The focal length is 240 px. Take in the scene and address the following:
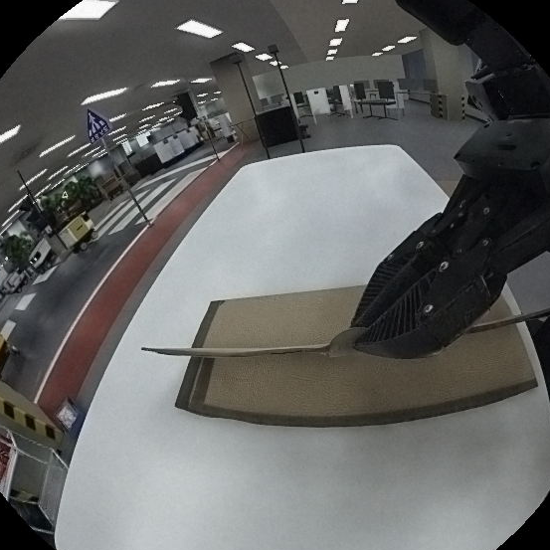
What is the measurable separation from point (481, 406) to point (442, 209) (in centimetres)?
35.2

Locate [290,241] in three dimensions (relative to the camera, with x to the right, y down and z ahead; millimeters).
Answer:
(27, -57, 396)

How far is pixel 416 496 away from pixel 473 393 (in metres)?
0.107

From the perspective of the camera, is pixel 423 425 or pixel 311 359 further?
pixel 311 359

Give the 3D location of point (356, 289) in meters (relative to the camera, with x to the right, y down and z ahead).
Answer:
(0.099, 0.018, 0.275)

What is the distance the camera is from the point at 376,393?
0.183 meters

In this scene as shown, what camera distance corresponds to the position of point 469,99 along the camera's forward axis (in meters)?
0.224

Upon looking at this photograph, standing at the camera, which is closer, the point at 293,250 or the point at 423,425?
the point at 423,425

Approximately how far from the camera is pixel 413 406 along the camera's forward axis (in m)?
0.163

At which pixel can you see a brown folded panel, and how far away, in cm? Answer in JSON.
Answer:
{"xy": [318, 371], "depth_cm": 21.7}

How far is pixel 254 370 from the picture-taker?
236 millimetres

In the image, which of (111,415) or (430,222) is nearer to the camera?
(430,222)

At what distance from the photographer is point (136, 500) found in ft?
0.461

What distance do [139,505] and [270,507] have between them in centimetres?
15.1

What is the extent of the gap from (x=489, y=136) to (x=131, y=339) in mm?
474

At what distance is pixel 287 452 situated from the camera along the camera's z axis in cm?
16.9

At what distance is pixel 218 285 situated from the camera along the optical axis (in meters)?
0.362

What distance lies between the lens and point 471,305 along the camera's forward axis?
79 millimetres
